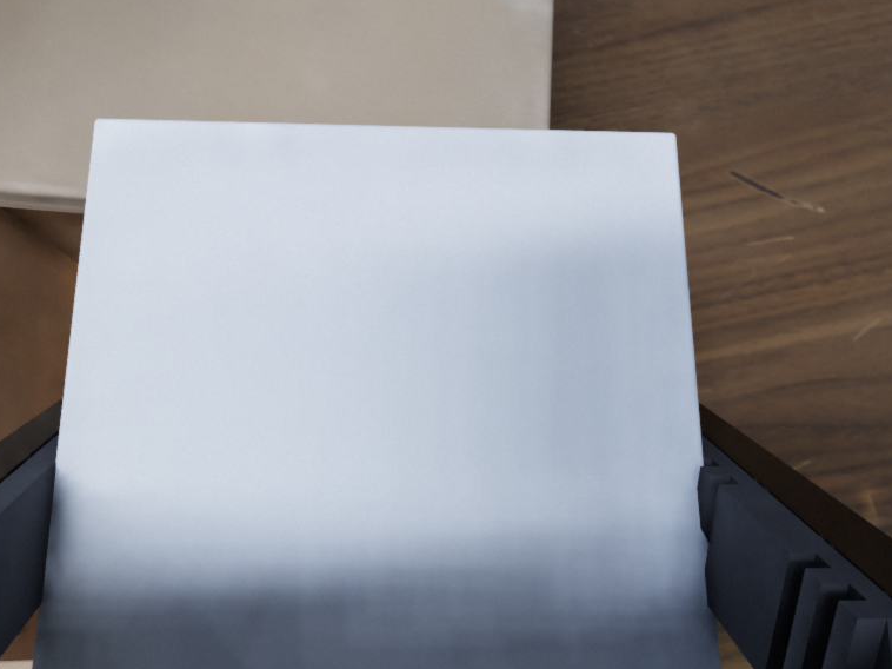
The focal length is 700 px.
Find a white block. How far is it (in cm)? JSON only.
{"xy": [251, 554], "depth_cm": 6.7}
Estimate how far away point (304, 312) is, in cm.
7.3
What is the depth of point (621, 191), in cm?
7.7
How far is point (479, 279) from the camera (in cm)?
7.4
